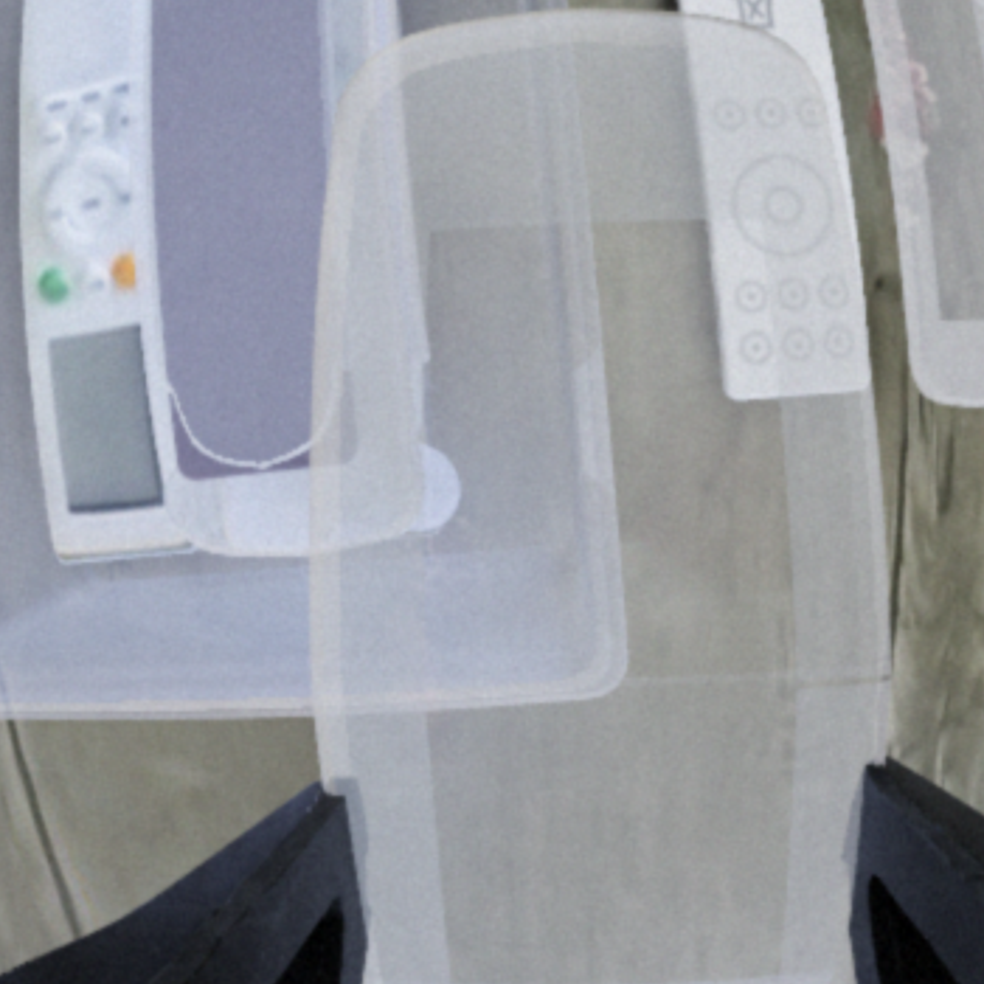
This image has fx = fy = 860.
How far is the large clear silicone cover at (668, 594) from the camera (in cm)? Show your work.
Physical span ≈ 6.2 cm
Edges: (309, 594), (887, 594)
Apparent span = 887 − 309 = 578 px
Distance from the camera = focal length × physical span / apparent span = 860 × 6.2 / 578 = 9.2 cm
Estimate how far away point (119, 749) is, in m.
0.260
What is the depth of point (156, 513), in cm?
22.5
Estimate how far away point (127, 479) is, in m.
0.224
